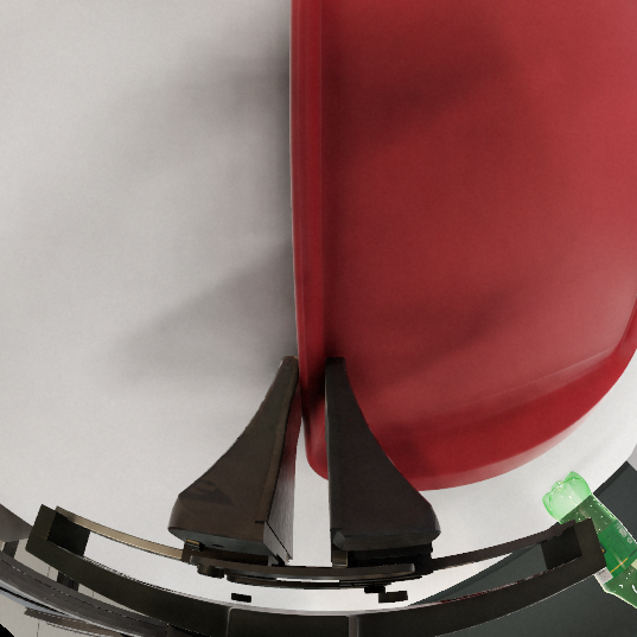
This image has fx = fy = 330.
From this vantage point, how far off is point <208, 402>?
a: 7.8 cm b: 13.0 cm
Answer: b: 13.0 cm
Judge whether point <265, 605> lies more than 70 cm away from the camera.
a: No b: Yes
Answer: a: No
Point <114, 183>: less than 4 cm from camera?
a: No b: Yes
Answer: a: No
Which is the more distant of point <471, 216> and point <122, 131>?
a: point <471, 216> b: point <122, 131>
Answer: a: point <471, 216>
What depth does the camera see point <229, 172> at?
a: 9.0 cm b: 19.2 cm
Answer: a: 9.0 cm
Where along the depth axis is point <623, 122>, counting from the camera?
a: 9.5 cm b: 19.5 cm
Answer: a: 9.5 cm
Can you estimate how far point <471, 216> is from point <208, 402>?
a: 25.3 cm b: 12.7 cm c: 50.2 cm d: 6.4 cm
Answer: b: 12.7 cm
